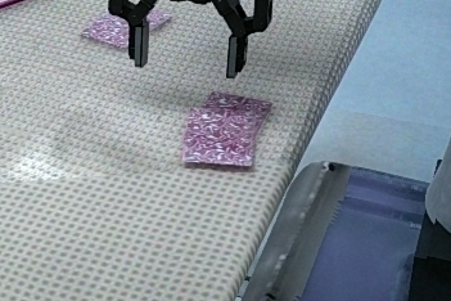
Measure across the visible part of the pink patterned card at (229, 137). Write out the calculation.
Real span ≈ 5.7 cm
Edge pixels: (186, 134), (254, 139)
Apparent span = √((254 − 186)² + (139 − 134)²) = 68 px
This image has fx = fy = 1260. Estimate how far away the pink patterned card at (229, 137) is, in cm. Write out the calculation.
Depth = focal length × real span / apparent span = 1260 × 5.7 / 68 = 105.6 cm
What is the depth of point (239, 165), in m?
1.025
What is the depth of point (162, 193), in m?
1.002
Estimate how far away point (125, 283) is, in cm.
90.5
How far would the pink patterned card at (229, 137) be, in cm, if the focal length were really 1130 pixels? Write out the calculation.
Depth = focal length × real span / apparent span = 1130 × 5.7 / 68 = 94.7 cm
